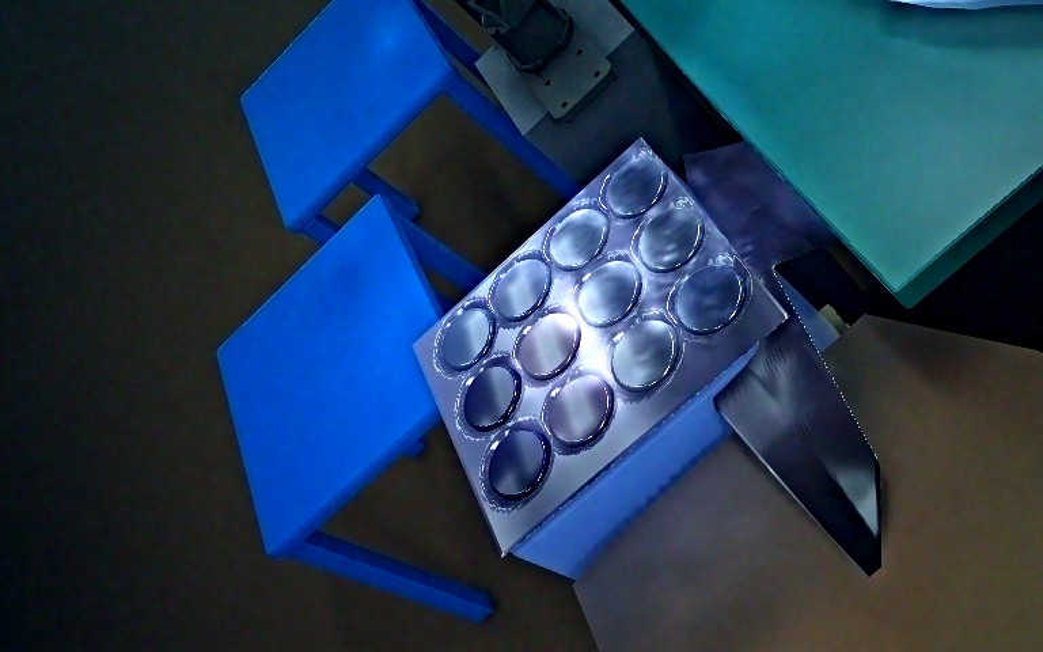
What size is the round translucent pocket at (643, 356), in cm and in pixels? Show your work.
Real size ≈ 6.2 cm
Edges: (618, 383), (672, 328)
Size in the image = √((672 − 618)² + (383 − 328)²) = 77 px
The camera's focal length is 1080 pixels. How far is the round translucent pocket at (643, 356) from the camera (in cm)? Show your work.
Distance = focal length × real size ÷ size in the image = 1080 × 6.2 ÷ 77 = 87.0 cm
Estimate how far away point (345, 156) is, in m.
1.732
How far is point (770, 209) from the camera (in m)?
0.917
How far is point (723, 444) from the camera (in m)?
0.857
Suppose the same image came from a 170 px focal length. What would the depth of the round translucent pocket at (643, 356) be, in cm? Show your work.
Distance = focal length × real size ÷ size in the image = 170 × 6.2 ÷ 77 = 13.7 cm
